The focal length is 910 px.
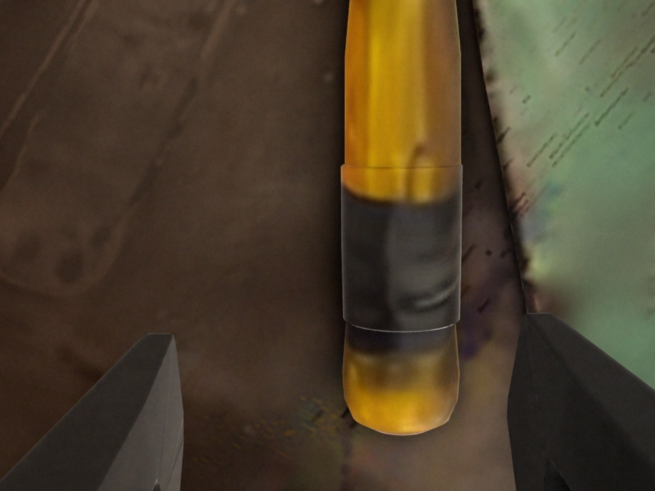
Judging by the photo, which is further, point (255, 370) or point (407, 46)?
point (255, 370)

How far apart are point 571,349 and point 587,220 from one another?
6.8 centimetres

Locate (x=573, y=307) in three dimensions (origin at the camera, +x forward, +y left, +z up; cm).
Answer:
(14.5, -3.9, -1.0)

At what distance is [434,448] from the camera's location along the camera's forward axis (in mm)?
152

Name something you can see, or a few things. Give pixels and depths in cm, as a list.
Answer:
- yellow screwdriver [390, 129]: 12.7 cm

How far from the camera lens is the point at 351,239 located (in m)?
0.13

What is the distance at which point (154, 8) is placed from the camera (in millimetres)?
141

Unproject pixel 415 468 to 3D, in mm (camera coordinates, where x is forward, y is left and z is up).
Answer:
(153, -15, -37)

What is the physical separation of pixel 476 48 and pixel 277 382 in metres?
0.06

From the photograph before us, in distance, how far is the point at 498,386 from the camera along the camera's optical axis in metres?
0.15

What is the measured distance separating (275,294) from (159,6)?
0.161ft

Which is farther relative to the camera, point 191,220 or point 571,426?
point 191,220

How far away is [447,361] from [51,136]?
0.234 ft

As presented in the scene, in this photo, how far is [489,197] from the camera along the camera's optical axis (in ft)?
0.48

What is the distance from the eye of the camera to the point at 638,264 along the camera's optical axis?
0.471 ft

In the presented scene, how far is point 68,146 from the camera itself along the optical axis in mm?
145

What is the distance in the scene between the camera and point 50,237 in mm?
147

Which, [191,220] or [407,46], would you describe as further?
[191,220]
